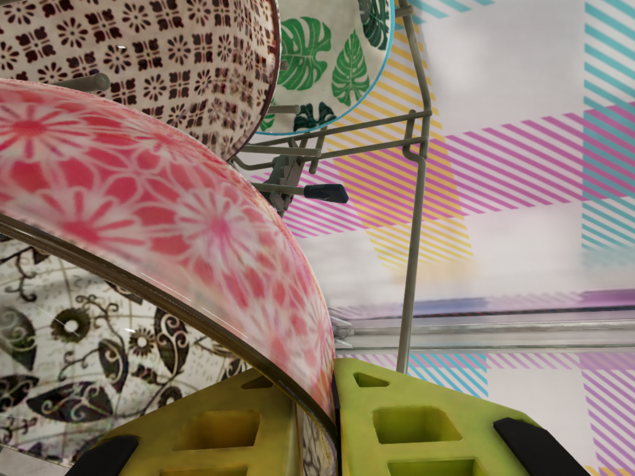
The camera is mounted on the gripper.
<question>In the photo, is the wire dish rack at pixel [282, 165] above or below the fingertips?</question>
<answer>above</answer>
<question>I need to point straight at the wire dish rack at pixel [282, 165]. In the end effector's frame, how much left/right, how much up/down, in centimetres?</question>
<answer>left by 1.6cm / down by 3.6cm</answer>
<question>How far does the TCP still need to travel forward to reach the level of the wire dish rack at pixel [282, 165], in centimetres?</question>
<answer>about 21.2cm</answer>
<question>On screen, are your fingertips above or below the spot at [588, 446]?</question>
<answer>above</answer>
